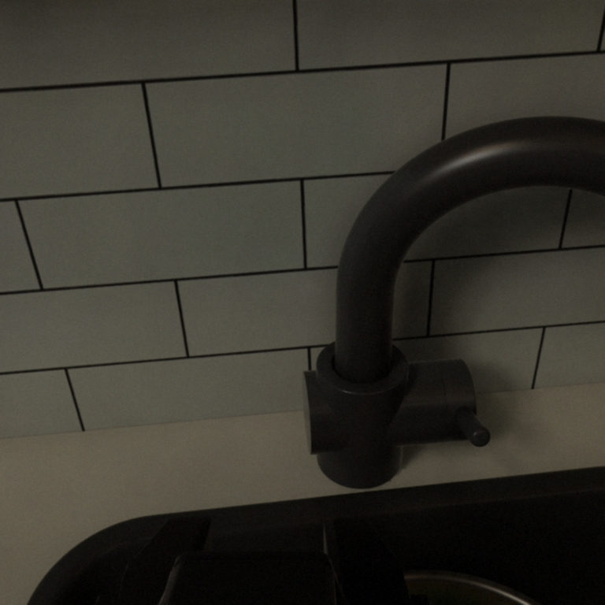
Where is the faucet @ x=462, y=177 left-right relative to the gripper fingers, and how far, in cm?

5.4 cm right, roughly.

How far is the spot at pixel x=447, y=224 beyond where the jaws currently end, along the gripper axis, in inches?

Looks like 3.4 in.

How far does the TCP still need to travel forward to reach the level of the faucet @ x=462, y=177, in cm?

2.4 cm from the fingertips.

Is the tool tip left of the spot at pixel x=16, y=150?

no

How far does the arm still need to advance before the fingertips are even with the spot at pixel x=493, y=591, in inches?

1.6 in or so.

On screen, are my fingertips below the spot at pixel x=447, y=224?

Yes.

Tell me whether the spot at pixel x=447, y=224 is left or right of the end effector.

Right, as far as I can tell.

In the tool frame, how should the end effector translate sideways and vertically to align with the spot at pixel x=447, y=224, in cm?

The alignment correction needed for the spot at pixel x=447, y=224 in the gripper's own frame is 6.3 cm right and 8.1 cm up.

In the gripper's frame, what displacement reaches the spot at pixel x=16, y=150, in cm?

Shift 8.5 cm left, 10.7 cm up and 6.1 cm forward.

